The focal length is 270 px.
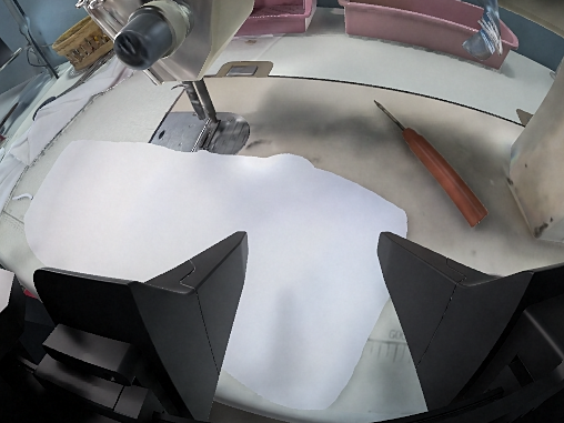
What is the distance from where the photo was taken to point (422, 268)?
0.073 meters

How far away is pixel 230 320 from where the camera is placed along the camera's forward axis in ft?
0.272

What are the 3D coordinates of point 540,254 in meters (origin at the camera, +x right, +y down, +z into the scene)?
(0.204, 0.034, 0.137)

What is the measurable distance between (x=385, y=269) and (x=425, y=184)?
111mm

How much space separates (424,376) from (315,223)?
116 mm

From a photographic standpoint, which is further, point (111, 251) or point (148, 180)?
point (148, 180)

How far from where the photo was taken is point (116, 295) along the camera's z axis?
0.035 m

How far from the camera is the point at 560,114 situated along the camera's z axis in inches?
4.01

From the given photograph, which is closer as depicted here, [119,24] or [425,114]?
[119,24]

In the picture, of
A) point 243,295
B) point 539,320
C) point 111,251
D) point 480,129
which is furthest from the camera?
point 480,129

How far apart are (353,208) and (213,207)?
9.6cm

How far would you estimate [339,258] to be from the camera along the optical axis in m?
0.157

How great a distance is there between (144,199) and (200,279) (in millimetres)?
161

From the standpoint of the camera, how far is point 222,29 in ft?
0.350

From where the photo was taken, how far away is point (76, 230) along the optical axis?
18.9 cm

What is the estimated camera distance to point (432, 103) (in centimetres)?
21.6

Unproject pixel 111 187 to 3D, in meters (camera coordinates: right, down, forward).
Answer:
(-0.154, -0.022, 0.205)
